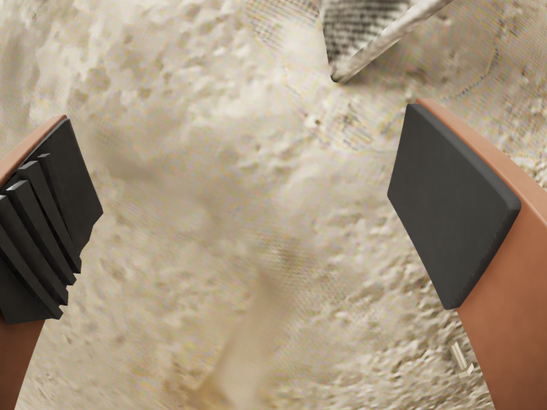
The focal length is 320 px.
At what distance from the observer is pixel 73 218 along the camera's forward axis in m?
0.06

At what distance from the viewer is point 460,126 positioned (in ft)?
0.17

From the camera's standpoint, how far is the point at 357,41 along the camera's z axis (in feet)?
0.37

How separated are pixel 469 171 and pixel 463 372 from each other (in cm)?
17.1

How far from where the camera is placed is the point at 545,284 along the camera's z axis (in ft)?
0.10

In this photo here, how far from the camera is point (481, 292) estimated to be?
45mm

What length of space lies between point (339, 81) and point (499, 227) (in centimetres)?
11.3

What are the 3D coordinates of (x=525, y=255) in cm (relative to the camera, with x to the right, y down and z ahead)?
(3.6, 0.8, 3.5)

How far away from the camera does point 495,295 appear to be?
41 mm

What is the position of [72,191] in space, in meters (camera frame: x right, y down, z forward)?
(-0.042, -0.002, 0.058)

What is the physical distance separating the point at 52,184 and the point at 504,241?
77mm

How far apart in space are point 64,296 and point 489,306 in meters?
0.07

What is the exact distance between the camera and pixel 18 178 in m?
0.04

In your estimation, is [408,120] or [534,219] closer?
[534,219]

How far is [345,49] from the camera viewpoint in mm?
120

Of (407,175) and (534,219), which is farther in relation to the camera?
(407,175)
